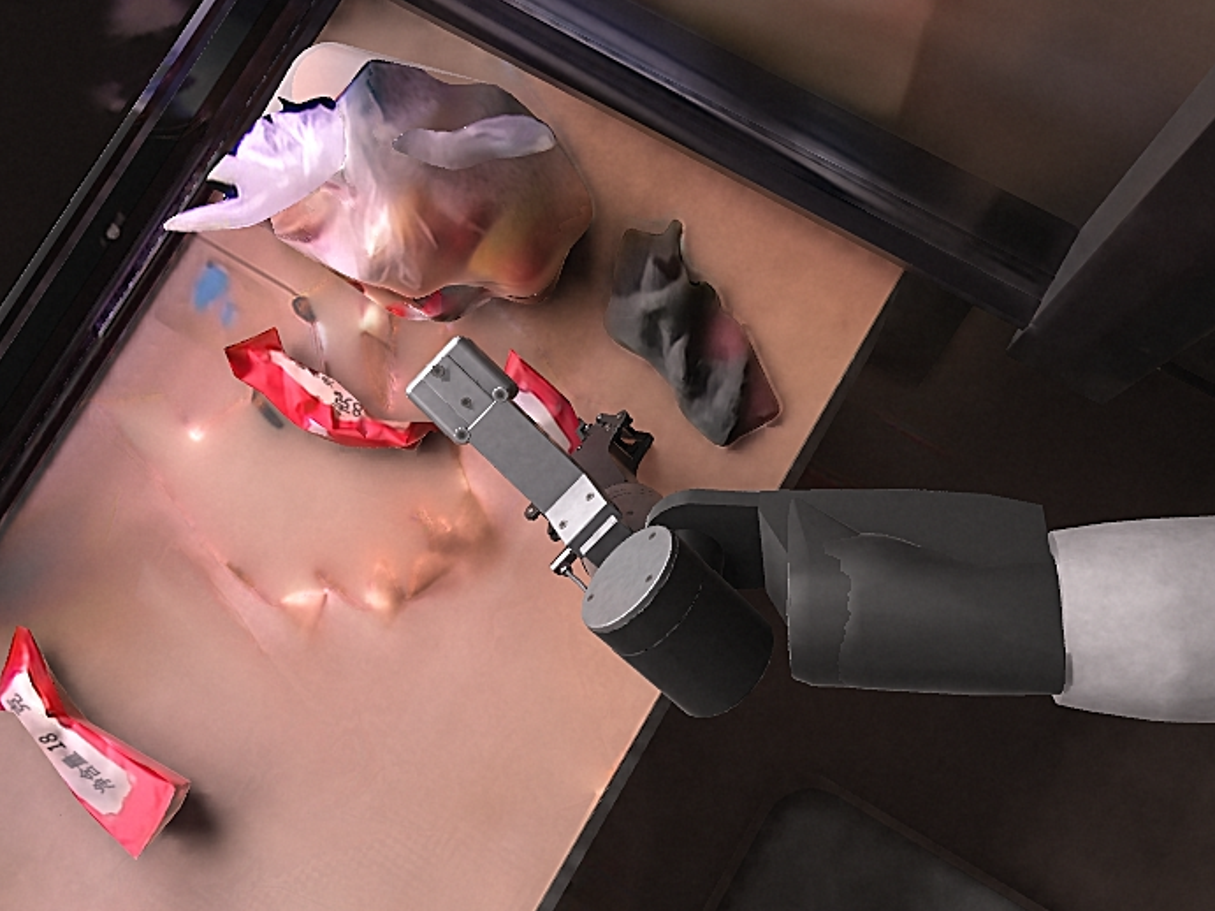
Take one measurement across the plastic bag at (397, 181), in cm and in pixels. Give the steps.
Physical size ≈ 22.8 cm
Edges: (251, 127), (571, 246)
Size in pixels = √((571 - 251)² + (246 - 127)²) = 341 px
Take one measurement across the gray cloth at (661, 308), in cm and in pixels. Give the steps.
Physical size ≈ 16.6 cm
Edges: (621, 239), (738, 437)
Size in pixels = √((738 - 621)² + (437 - 239)²) = 230 px
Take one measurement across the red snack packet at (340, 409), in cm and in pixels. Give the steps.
Physical size ≈ 14.4 cm
Edges: (232, 344), (408, 450)
Size in pixels = √((408 - 232)² + (450 - 344)²) = 205 px
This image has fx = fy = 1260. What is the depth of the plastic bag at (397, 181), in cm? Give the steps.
Depth = focal length × physical size / size in pixels = 1260 × 22.8 / 341 = 84.2 cm
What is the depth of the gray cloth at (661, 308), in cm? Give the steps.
Depth = focal length × physical size / size in pixels = 1260 × 16.6 / 230 = 90.9 cm
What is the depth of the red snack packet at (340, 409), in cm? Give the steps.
Depth = focal length × physical size / size in pixels = 1260 × 14.4 / 205 = 88.5 cm
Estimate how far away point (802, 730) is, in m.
1.737
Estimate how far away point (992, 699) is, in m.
1.721
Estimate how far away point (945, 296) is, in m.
1.377
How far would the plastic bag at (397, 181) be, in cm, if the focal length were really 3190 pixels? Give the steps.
Depth = focal length × physical size / size in pixels = 3190 × 22.8 / 341 = 213.3 cm
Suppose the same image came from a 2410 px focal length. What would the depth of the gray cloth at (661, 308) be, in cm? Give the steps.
Depth = focal length × physical size / size in pixels = 2410 × 16.6 / 230 = 173.9 cm
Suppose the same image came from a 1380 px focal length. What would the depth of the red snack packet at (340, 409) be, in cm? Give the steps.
Depth = focal length × physical size / size in pixels = 1380 × 14.4 / 205 = 96.9 cm
